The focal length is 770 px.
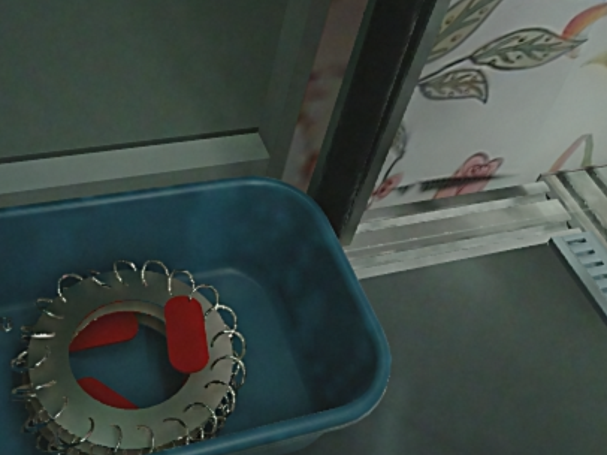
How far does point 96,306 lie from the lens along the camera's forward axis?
1.406ft

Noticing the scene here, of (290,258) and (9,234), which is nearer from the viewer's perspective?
(9,234)

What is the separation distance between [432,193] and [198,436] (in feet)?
0.895

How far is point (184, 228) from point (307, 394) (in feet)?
0.401

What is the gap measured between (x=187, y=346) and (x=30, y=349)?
0.084 meters

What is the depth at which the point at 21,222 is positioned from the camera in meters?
0.412

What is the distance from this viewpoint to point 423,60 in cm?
42.9

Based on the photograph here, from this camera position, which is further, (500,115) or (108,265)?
(500,115)

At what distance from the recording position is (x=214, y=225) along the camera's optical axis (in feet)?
1.552

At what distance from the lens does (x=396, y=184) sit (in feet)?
1.874

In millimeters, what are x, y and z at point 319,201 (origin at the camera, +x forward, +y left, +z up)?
(463, -9, 16)

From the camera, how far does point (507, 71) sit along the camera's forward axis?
0.526 meters

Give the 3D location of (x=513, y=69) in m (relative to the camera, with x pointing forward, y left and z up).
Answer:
(0.527, -0.140, 0.106)

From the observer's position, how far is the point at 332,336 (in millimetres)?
443

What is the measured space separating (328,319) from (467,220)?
19.0 centimetres

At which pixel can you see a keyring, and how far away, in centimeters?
(186, 325), 43.1 centimeters

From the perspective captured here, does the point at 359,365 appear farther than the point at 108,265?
No

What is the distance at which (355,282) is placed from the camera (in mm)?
430
